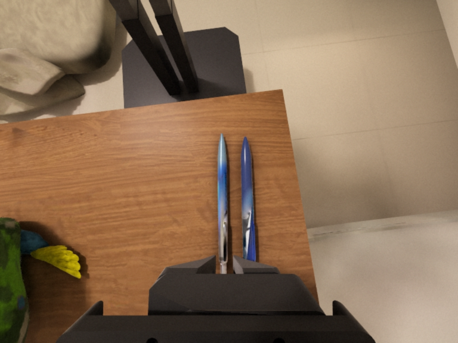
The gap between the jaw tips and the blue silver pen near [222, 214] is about 44 mm.
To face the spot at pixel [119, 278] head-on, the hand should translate 108 mm left and 24 mm down.
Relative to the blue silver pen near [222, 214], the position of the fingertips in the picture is lower.
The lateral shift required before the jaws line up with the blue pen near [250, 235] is 26 mm right.
